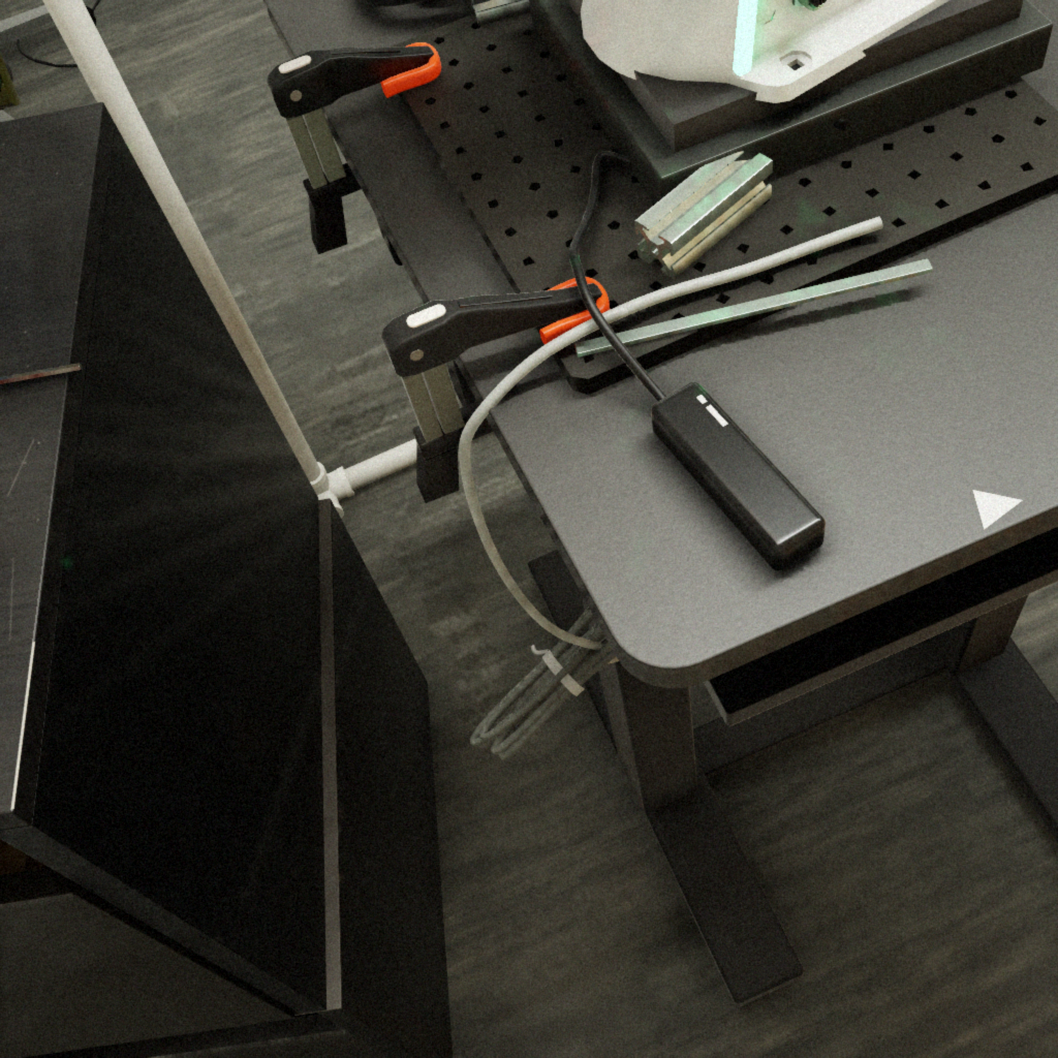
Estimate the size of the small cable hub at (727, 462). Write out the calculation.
True size ≈ 10.2 cm
Edges: (669, 394), (807, 554)
Size in the image = √((807 − 669)² + (554 − 394)²) = 211 px
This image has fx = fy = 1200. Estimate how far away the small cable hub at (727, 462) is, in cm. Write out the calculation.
Distance = focal length × true size / size in the image = 1200 × 10.2 / 211 = 58.0 cm
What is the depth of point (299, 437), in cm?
166.0
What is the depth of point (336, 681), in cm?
111.8
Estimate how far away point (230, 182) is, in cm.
219.5
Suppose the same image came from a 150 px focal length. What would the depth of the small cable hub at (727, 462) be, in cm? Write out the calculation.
Distance = focal length × true size / size in the image = 150 × 10.2 / 211 = 7.3 cm
